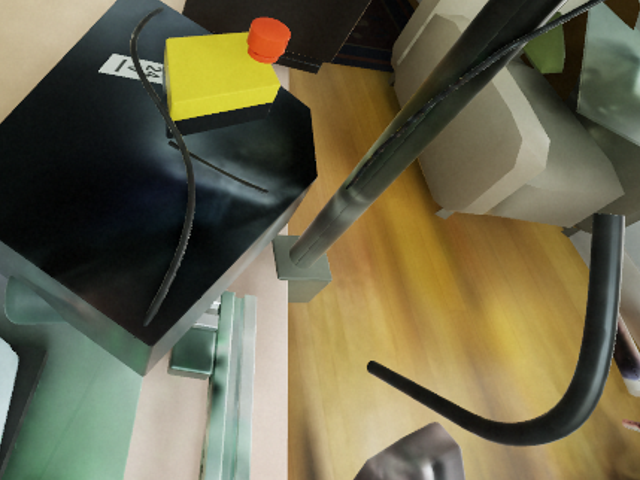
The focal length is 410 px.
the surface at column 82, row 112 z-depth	31.2 cm
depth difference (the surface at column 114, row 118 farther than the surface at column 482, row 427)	11.8 cm
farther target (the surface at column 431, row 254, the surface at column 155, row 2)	The surface at column 431, row 254
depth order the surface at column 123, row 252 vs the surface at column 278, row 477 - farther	The surface at column 278, row 477
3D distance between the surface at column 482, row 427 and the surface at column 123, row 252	22.5 cm
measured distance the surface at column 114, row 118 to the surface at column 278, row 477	34.9 cm
